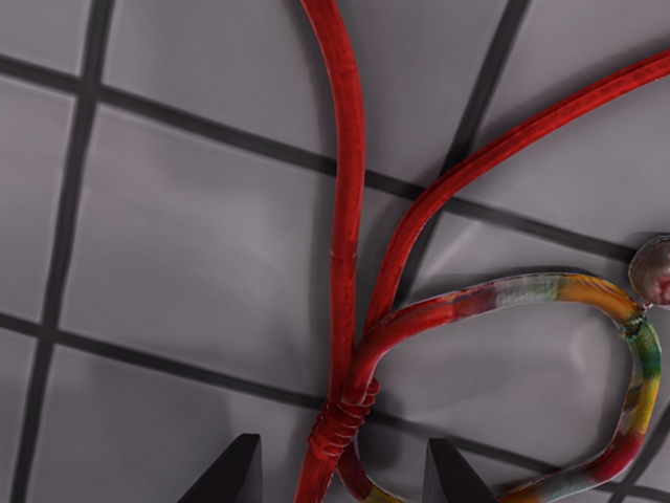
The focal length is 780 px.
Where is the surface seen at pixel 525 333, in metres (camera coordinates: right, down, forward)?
(0.028, 0.012, 0.113)

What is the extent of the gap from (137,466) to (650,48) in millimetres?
97

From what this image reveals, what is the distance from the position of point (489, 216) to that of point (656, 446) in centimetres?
4.9

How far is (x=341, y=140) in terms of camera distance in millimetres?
94

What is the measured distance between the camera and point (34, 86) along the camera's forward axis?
9.8 centimetres

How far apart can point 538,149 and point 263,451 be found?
0.064m

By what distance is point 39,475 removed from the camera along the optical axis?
0.127m

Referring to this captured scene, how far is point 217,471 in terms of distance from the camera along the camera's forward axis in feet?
0.318

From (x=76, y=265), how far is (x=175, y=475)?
0.129 feet

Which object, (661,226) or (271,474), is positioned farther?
(271,474)

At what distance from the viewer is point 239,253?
4.24 inches

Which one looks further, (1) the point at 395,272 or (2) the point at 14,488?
(2) the point at 14,488

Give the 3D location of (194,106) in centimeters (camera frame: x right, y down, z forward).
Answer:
(-1.8, -1.8, 9.8)

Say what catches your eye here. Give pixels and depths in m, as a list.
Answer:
- multicolour string bracelet (660, 272): 0.100 m
- red string bracelet (540, 125): 0.093 m

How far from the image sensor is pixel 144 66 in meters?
0.096

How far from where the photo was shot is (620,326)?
107mm

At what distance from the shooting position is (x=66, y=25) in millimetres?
94

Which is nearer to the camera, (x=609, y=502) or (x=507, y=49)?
(x=507, y=49)
